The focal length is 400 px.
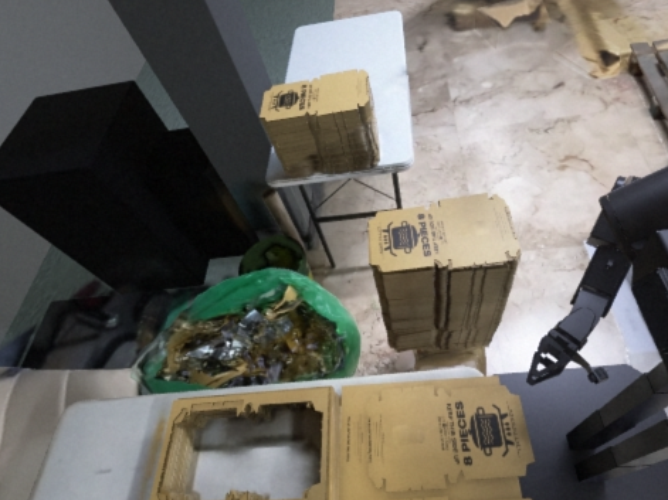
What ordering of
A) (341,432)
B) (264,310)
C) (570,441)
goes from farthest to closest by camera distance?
(264,310) → (570,441) → (341,432)

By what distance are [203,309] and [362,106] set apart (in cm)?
97.5

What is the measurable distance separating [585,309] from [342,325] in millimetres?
875

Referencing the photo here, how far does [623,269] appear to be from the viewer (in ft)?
2.68

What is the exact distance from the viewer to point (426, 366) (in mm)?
1408

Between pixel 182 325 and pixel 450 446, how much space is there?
114.6cm

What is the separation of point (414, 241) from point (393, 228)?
7.4 cm

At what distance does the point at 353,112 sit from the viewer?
1341 mm

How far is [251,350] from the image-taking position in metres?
1.51

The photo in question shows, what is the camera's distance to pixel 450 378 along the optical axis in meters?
0.98

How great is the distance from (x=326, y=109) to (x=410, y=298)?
692 mm

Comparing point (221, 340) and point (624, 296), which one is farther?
point (624, 296)

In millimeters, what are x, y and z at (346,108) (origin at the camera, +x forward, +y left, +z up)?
(1343, -50, 459)

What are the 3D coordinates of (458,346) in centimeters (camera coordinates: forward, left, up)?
(132.1, -43.2, -33.3)

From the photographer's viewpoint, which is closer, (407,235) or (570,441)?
(407,235)

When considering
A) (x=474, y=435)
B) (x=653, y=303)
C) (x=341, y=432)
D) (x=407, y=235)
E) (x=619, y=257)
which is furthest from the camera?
(x=407, y=235)

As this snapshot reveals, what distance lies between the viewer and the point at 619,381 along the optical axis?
131.7 centimetres

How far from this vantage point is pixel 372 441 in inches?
36.85

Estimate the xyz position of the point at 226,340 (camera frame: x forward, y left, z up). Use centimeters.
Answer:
(152.7, 39.3, -34.4)

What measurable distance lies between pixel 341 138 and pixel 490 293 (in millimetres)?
751

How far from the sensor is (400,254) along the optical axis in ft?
3.37

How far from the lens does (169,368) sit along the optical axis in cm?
160.2

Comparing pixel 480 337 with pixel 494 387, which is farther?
pixel 480 337
